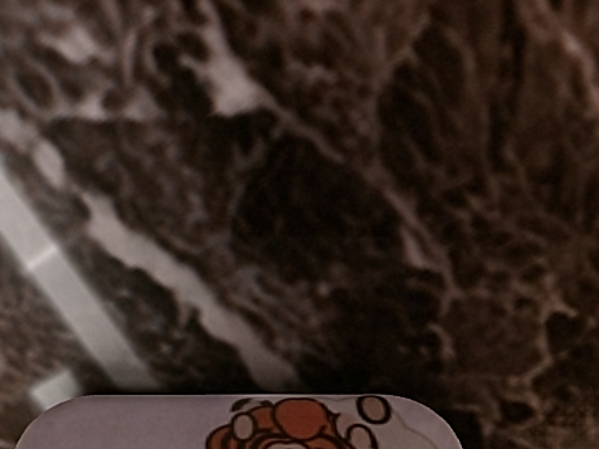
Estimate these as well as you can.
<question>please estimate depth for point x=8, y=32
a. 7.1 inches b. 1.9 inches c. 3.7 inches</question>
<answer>c.</answer>
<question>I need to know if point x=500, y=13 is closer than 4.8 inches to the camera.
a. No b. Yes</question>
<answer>b.</answer>
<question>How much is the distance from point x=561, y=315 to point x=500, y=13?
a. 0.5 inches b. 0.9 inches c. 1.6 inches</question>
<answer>c.</answer>
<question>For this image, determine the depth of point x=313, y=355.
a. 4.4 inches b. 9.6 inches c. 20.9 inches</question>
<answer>a.</answer>
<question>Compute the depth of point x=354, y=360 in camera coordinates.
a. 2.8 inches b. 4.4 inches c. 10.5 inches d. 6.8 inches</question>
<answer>b.</answer>
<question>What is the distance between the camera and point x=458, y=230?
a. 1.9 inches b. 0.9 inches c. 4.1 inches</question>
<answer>c.</answer>
